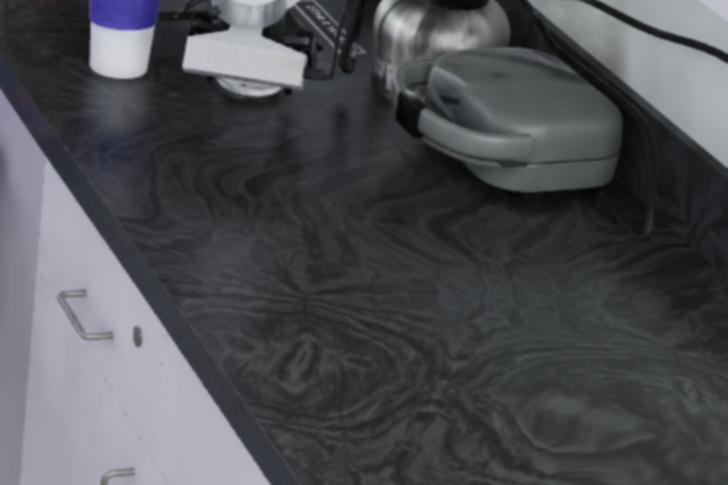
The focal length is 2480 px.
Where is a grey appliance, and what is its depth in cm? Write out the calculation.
Location: (546, 112)
Edges: (397, 122), (621, 122)
Size in pixels = 621 − 397 = 224 px
Actual size ≈ 24.6 cm
Depth = focal length × actual size ÷ size in pixels = 2480 × 24.6 ÷ 224 = 272.4 cm
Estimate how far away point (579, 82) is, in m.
2.80
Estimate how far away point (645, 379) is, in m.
2.38
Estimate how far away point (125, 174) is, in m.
2.67
